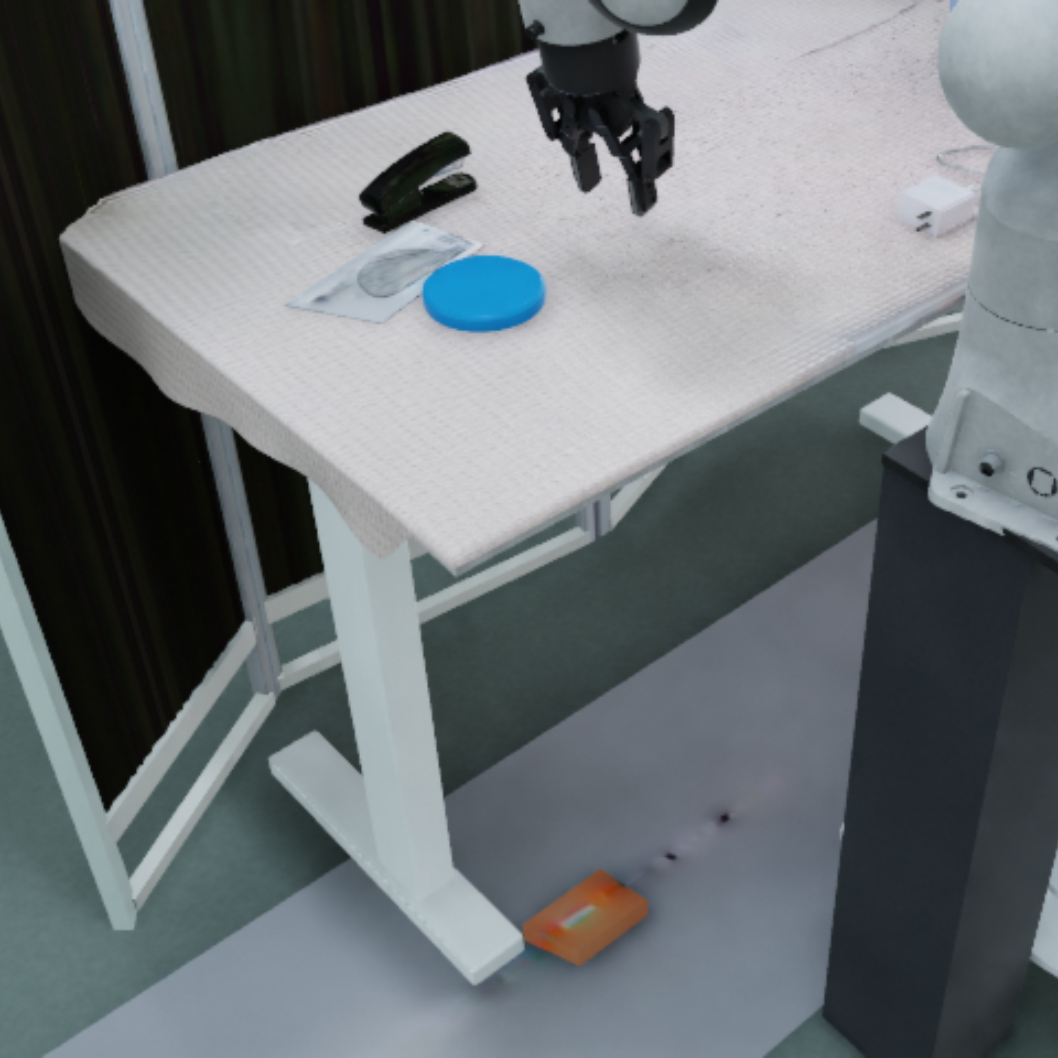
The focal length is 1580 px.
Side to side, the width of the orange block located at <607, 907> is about 0.07 m.
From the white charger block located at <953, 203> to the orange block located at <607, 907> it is 0.84 m.
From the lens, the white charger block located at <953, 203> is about 1.41 m away.
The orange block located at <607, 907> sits 1.73 m from the camera.
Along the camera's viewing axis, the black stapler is 1.41 m out.
